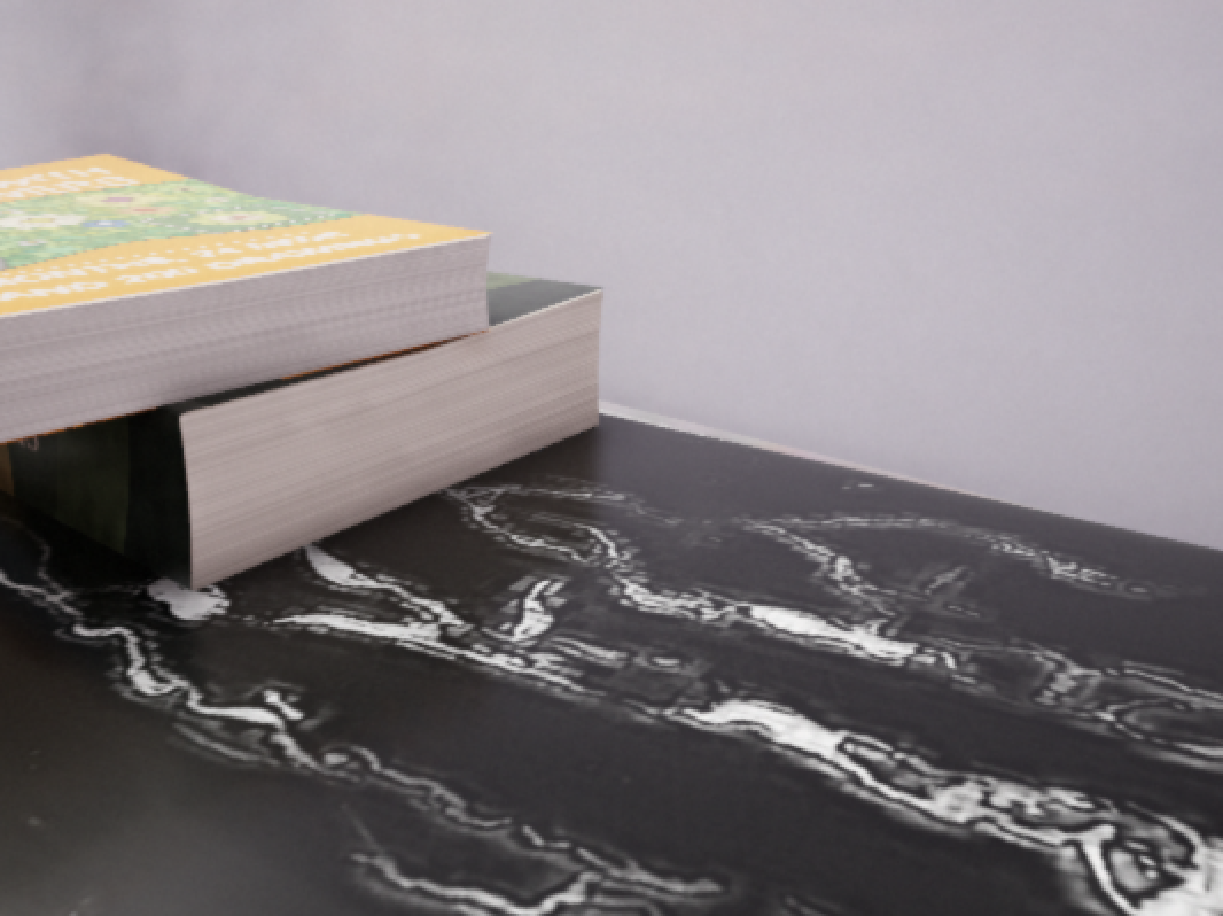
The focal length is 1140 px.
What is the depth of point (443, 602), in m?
0.212
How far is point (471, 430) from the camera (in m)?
0.268
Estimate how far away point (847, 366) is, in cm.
35.0
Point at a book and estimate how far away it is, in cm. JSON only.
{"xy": [235, 476], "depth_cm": 21.7}
